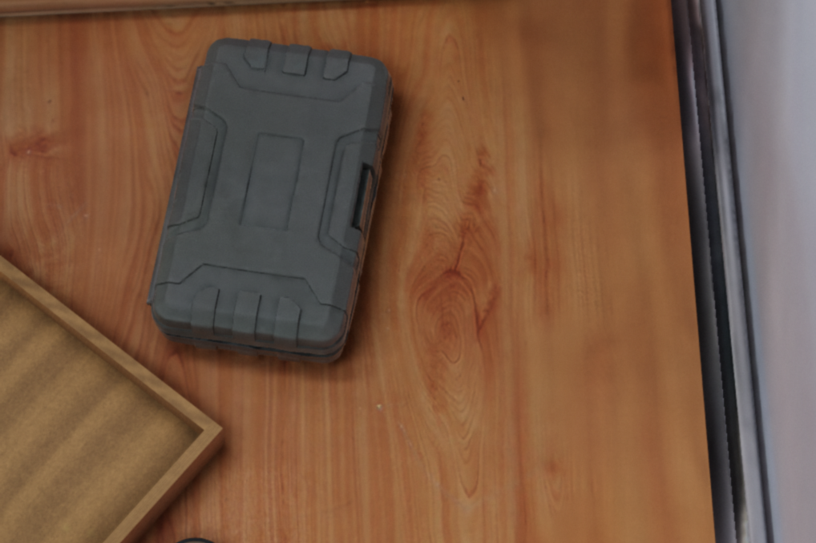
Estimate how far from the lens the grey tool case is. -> 1.91m
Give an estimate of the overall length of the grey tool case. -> 0.20m
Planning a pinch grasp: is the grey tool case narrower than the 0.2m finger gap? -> Yes
